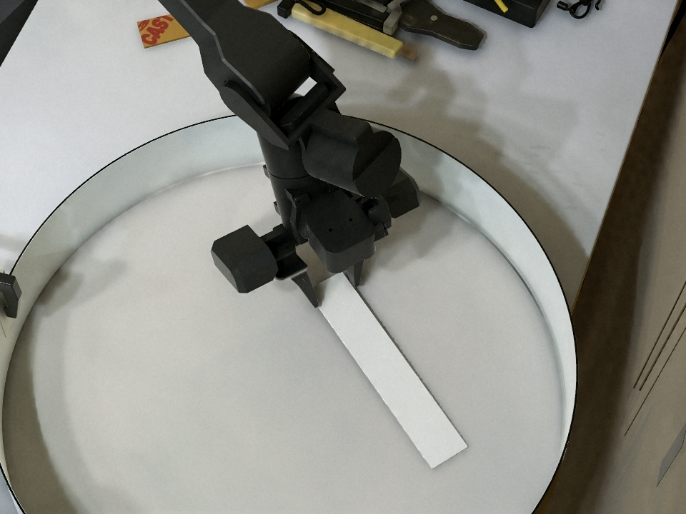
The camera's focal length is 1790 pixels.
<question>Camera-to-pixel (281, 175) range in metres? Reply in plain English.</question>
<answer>The scene depth at pixel (281, 175) is 1.53 m.</answer>
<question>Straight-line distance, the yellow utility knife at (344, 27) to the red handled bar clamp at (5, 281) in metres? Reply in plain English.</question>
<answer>The yellow utility knife at (344, 27) and the red handled bar clamp at (5, 281) sit about 0.47 m from each other.</answer>
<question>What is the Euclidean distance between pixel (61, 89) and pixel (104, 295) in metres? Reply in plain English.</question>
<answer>The real-world distance between pixel (61, 89) and pixel (104, 295) is approximately 0.24 m.</answer>
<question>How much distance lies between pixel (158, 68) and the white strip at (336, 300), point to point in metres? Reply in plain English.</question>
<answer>Taking depth into account, pixel (158, 68) and the white strip at (336, 300) are 0.32 m apart.</answer>
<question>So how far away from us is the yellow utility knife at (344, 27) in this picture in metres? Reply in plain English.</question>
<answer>The distance between the lens and the yellow utility knife at (344, 27) is 1.79 m.</answer>
